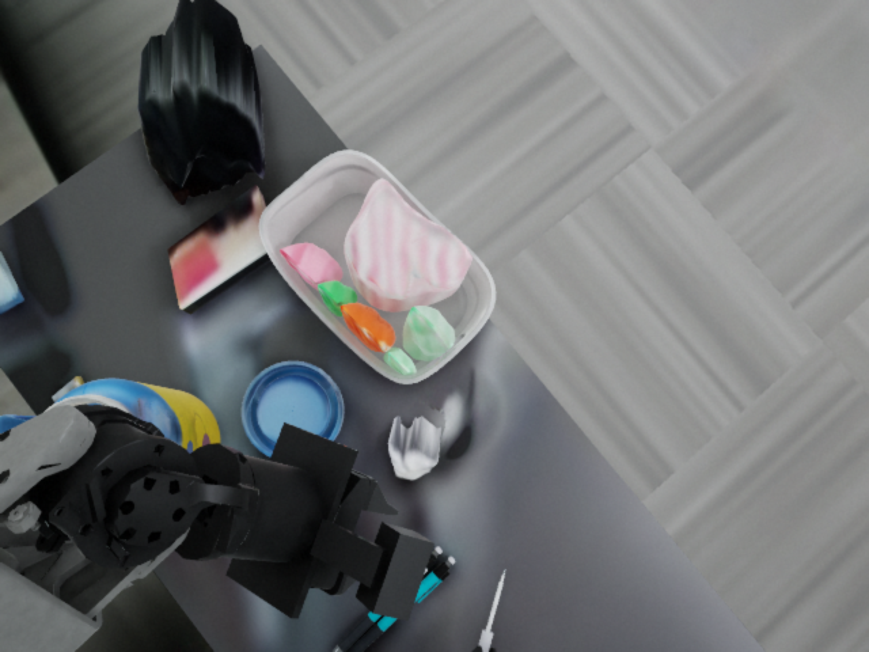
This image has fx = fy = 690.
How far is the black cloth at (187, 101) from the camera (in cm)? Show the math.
Real size: about 11.7 cm
Edges: (137, 111), (259, 87)
Apparent size = sqrt((259 - 137)^2 + (111 - 87)^2) = 124 px
Depth = focal length * real size / apparent size = 690 * 11.7 / 124 = 65.1 cm
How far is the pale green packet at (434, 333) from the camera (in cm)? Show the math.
Real size: about 4.6 cm
Edges: (403, 333), (454, 333)
Apparent size = 454 - 403 = 51 px
Depth = focal length * real size / apparent size = 690 * 4.6 / 51 = 62.2 cm
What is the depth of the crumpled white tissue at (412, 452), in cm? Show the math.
Real size: about 6.0 cm
Edges: (410, 480), (416, 417)
Apparent size = sqrt((416 - 410)^2 + (480 - 417)^2) = 63 px
Depth = focal length * real size / apparent size = 690 * 6.0 / 63 = 65.7 cm
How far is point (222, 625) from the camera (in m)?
0.629
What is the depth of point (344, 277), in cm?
68.1
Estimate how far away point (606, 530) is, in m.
0.662
